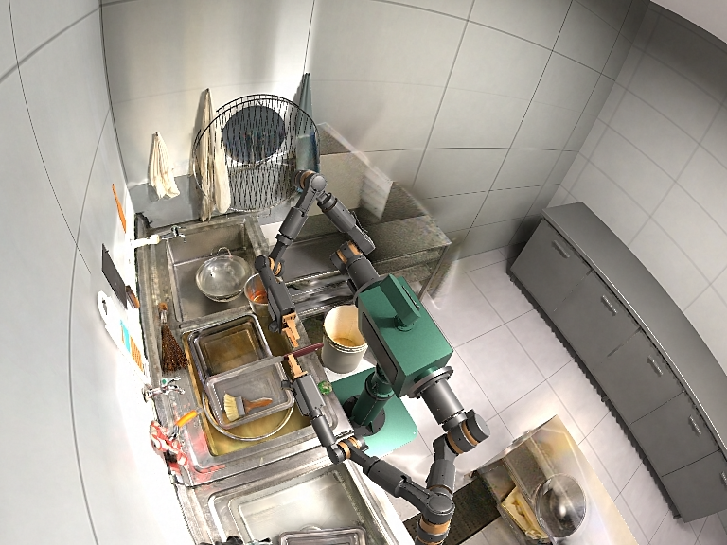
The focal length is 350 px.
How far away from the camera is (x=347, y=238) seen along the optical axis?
214.7 centimetres

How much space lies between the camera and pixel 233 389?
3.972 ft

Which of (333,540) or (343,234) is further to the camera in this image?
(343,234)

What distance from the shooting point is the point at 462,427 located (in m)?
0.945

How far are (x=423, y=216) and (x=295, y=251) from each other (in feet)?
3.207

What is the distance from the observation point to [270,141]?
1496 mm

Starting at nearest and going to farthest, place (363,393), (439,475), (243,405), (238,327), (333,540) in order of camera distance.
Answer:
(439,475)
(333,540)
(243,405)
(238,327)
(363,393)

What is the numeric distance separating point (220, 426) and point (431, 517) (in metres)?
0.834

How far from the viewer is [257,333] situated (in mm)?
1348

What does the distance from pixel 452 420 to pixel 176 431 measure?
0.796 meters

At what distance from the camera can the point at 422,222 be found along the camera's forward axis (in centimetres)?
240.5

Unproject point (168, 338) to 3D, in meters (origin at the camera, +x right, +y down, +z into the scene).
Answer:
(-0.717, 0.243, 1.152)

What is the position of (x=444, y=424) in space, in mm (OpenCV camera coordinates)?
(241, 453, 967)

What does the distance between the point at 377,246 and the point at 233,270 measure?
0.891m

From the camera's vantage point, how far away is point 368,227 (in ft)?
7.404

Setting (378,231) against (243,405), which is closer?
(243,405)

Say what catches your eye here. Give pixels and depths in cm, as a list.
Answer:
- wooden handled cleaver (111, 276): 81.6 cm
- knife (273, 360): 88.6 cm
- large metal tray (212, 344): 127.3 cm
- round metal basin (280, 426): 115.8 cm

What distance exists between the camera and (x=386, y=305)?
113.1cm
